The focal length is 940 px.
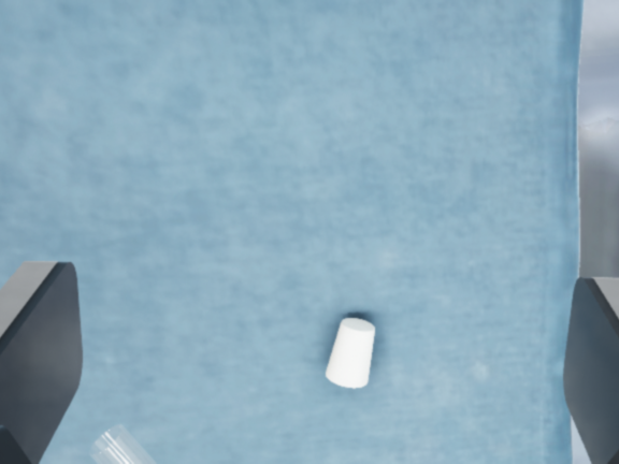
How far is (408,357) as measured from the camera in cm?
44.3

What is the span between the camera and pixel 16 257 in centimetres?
42.5

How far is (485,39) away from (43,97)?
0.186m

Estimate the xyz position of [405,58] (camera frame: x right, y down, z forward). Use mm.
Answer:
(40, -72, 392)

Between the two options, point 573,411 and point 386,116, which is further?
point 386,116

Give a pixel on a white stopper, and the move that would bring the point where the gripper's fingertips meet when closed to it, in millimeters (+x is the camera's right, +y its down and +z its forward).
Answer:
(357,345), offset (19, 37, 268)

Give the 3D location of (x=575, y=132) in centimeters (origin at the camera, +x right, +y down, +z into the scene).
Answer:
(11.5, -4.3, 40.5)

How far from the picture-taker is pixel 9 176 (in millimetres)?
412

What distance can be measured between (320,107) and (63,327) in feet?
0.881

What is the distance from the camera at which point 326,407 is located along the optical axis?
0.453m

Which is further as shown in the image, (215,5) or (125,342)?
(125,342)

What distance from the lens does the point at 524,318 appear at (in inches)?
17.13

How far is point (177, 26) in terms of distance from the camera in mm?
388

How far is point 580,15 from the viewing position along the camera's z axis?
38.7 centimetres

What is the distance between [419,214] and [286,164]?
0.206 ft

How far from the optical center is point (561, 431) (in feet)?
1.500

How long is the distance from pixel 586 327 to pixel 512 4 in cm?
27.0
